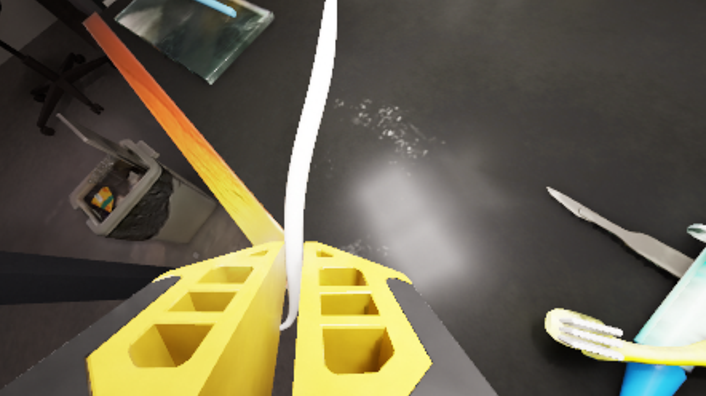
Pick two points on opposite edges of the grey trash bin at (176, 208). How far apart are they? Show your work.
True size ≈ 28.5 cm
Edge pixels: (86, 221), (150, 147)
Apparent size = √((150 − 86)² + (221 − 147)²) = 98 px
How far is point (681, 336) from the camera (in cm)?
10.9
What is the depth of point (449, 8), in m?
0.217
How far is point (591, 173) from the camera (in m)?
0.152
